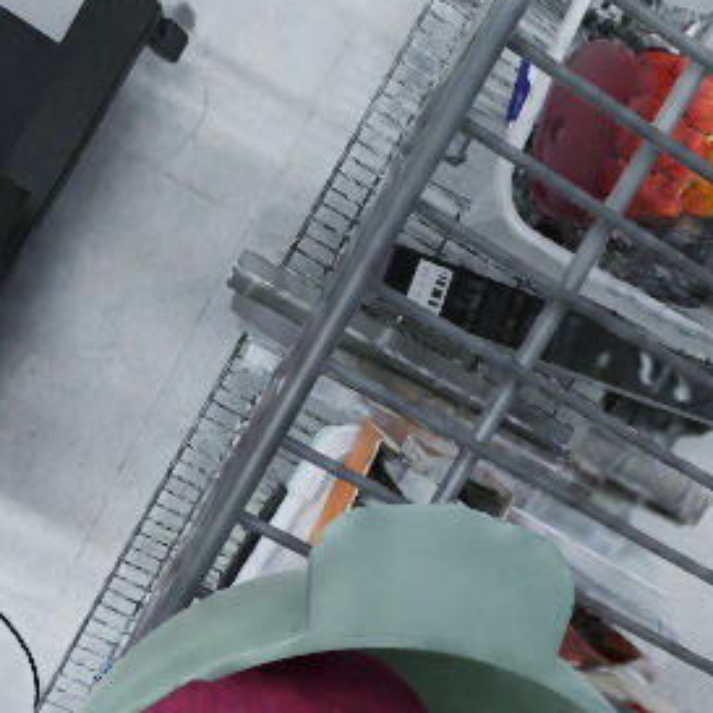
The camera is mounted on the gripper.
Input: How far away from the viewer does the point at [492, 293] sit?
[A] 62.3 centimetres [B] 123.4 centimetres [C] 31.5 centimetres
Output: [A] 62.3 centimetres
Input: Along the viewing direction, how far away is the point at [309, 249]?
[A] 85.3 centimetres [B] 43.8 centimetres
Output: [A] 85.3 centimetres
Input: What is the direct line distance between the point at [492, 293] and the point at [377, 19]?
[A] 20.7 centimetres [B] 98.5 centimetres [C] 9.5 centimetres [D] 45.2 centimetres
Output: [D] 45.2 centimetres
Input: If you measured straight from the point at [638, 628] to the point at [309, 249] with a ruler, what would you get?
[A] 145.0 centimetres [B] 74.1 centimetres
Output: [B] 74.1 centimetres
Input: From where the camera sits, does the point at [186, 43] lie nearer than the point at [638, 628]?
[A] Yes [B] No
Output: [B] No
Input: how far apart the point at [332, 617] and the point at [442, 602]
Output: 1.6 centimetres
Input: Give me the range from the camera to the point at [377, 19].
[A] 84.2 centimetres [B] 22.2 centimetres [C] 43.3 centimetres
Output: [A] 84.2 centimetres
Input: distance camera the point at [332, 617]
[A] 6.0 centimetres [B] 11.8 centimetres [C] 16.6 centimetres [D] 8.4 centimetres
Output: [D] 8.4 centimetres
